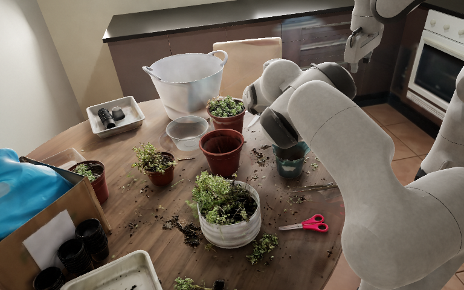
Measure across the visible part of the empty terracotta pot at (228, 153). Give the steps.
Physical span ≈ 12.2 cm
Edge pixels: (202, 152), (240, 152)
Span in pixels = 240 - 202 = 38 px
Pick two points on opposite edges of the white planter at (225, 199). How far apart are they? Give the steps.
Physical span ≈ 20.6 cm
Edge pixels: (217, 174), (241, 246)
Span in pixels = sqrt((241 - 217)^2 + (246 - 174)^2) = 76 px
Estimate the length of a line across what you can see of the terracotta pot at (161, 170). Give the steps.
Physical span ≈ 14.1 cm
Edge pixels: (135, 155), (173, 175)
Span in pixels = sqrt((173 - 135)^2 + (175 - 155)^2) = 43 px
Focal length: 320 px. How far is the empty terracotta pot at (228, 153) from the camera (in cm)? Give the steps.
Distance from the camera = focal length * physical span / span in pixels = 320 * 12.2 / 38 = 102.7 cm
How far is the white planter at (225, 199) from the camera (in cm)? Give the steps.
Distance from the camera = focal length * physical span / span in pixels = 320 * 20.6 / 76 = 86.7 cm
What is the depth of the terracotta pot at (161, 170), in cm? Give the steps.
Distance from the camera = focal length * physical span / span in pixels = 320 * 14.1 / 43 = 104.9 cm
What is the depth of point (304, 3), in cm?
241.9
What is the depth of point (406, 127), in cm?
255.8
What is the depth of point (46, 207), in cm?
72.9
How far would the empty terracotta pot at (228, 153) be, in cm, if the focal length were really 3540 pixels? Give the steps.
Distance from the camera = focal length * physical span / span in pixels = 3540 * 12.2 / 38 = 1136.5 cm
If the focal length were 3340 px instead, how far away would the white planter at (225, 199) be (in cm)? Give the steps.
Distance from the camera = focal length * physical span / span in pixels = 3340 * 20.6 / 76 = 905.3 cm
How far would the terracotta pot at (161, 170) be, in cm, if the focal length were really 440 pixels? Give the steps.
Distance from the camera = focal length * physical span / span in pixels = 440 * 14.1 / 43 = 144.3 cm
